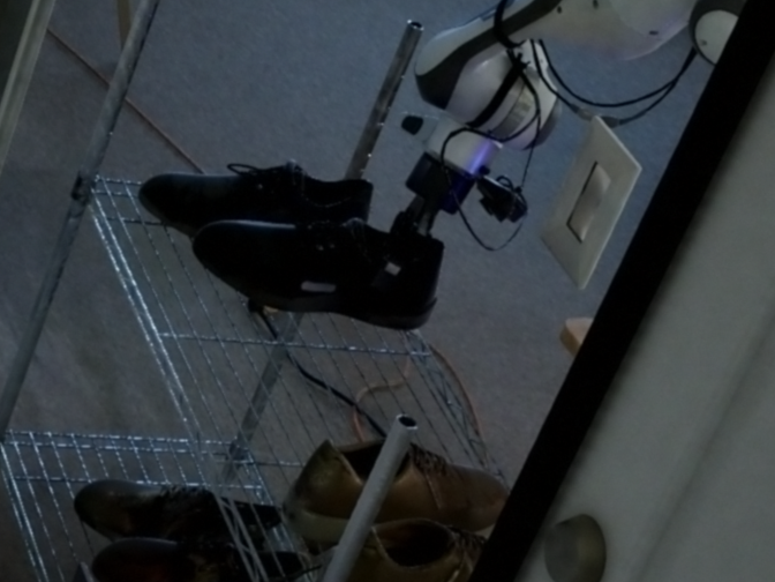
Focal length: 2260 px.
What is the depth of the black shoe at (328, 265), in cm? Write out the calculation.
Real size ≈ 31.1 cm
Edge pixels: (191, 243), (438, 284)
Size in pixels = √((438 - 191)² + (284 - 243)²) = 250 px
Depth = focal length × real size / size in pixels = 2260 × 31.1 / 250 = 281.1 cm
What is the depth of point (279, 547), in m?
3.343
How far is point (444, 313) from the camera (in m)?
4.249
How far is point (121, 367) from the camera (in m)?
3.708
